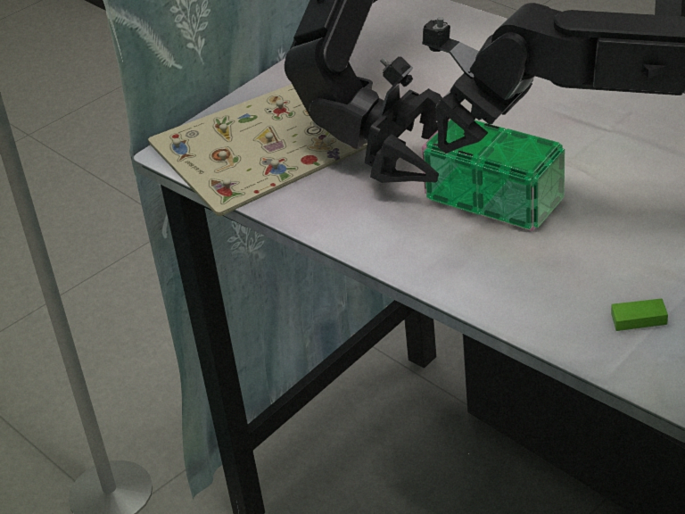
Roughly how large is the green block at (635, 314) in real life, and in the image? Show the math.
Actual size ~ 6.0 cm
Edges: (612, 317), (666, 311)
Apparent size = sqrt((666 - 612)**2 + (317 - 311)**2) = 54 px
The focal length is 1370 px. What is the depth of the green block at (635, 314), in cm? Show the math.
Distance from the camera = focal length * actual size / apparent size = 1370 * 6.0 / 54 = 152.2 cm
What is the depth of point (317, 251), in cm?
169.3
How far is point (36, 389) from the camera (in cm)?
265.4
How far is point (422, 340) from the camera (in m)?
2.55
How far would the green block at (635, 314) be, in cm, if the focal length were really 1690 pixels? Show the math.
Distance from the camera = focal length * actual size / apparent size = 1690 * 6.0 / 54 = 187.8 cm
